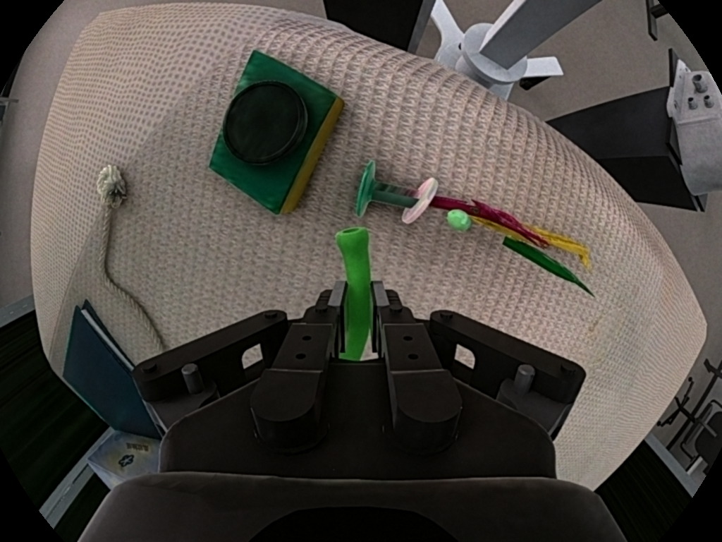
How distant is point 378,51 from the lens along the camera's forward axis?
0.556 feet

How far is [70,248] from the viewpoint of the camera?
21.0 centimetres

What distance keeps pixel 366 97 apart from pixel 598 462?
28.56 inches

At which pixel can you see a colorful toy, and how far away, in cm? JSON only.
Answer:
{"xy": [498, 219], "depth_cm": 15.8}

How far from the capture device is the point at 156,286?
8.67 inches

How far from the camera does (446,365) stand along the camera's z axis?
0.095 meters

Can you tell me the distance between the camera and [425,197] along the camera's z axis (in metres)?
0.160

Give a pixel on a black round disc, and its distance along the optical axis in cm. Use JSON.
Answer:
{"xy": [257, 138], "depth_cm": 15.5}

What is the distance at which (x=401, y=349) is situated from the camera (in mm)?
66

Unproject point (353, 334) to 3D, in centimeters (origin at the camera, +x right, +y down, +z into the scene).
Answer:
(-0.4, 3.3, 14.1)

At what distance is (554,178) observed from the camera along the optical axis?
0.191 m

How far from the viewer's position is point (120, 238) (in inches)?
8.17

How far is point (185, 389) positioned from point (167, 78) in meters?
0.270

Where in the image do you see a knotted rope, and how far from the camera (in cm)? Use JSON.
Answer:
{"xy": [112, 181], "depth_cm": 17.7}

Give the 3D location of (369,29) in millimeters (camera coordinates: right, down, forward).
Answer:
(14, -370, 310)

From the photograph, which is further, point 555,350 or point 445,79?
point 555,350

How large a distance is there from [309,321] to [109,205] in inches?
10.50

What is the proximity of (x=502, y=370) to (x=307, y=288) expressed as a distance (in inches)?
6.74

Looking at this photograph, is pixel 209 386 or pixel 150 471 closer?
pixel 209 386

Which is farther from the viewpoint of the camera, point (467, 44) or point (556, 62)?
point (556, 62)
